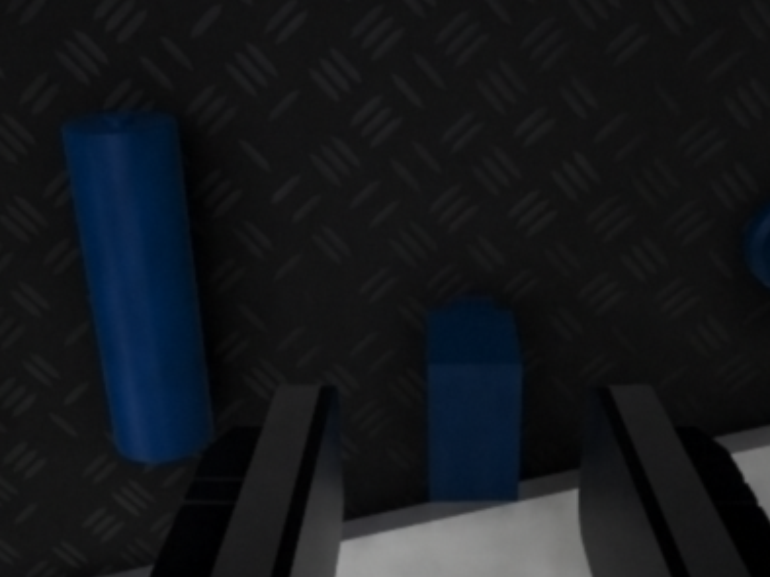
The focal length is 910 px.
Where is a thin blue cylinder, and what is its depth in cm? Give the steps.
Location: (126, 294)
Opposite edges: (116, 111), (174, 459)
Size in pixels = √((174 − 116)² + (459 − 111)²) = 353 px
True size ≈ 5.1 cm
Distance = focal length × true size / size in pixels = 910 × 5.1 / 353 = 13.1 cm
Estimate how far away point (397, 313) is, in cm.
14.2
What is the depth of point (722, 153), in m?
0.132
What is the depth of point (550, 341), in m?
0.144
